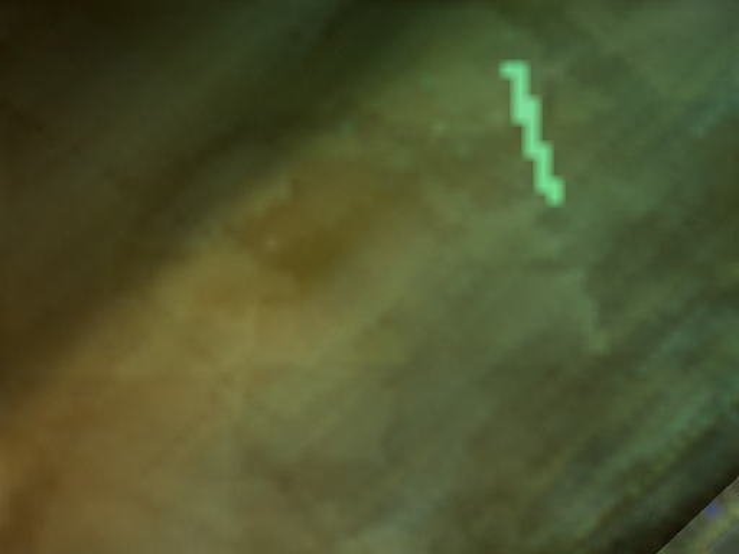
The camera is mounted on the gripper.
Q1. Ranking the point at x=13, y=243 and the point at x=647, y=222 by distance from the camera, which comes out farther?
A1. The point at x=13, y=243

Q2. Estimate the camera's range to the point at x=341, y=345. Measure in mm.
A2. 29 millimeters

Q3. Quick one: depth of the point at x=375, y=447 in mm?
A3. 25 millimeters

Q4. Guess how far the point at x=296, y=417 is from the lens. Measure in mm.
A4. 28 millimeters

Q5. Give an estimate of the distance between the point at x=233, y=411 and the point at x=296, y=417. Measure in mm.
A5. 3 millimeters

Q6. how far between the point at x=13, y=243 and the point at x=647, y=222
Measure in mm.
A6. 37 millimeters

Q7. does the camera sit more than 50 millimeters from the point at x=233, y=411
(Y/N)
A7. N

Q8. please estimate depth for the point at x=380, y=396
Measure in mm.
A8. 27 millimeters

